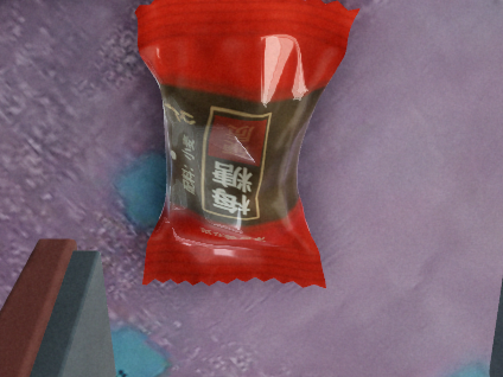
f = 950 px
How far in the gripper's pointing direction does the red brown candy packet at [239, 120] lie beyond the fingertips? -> 6 cm.
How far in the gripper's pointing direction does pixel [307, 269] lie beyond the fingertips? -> 7 cm.
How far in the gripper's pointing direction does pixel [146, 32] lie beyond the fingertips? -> 6 cm.
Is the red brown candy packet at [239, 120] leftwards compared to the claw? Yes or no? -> Yes.
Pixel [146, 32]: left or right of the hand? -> Left.
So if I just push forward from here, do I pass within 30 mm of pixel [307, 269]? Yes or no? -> No.
